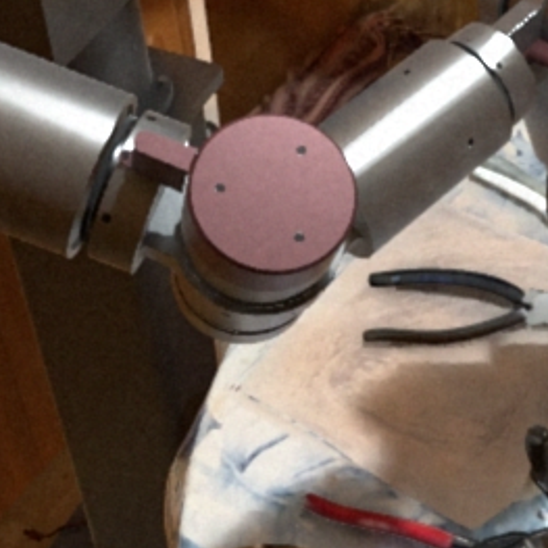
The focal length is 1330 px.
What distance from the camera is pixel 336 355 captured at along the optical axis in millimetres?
1111

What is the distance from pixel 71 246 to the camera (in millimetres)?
645

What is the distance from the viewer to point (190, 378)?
1.367 metres

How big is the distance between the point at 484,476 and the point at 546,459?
217 mm

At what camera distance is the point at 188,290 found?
0.631 meters

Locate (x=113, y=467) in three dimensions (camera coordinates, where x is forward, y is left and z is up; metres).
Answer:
(1.485, 0.171, -0.208)

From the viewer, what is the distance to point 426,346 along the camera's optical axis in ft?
3.646

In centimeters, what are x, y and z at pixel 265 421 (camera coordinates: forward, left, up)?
(107.4, 0.6, -11.7)

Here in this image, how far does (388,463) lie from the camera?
103.4 centimetres

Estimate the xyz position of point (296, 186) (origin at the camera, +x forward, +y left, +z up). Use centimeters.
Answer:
(57.7, -1.0, 3.8)

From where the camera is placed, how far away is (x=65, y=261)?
1.252 m

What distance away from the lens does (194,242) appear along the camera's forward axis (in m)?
0.583

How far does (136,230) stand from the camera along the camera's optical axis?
1.982 feet
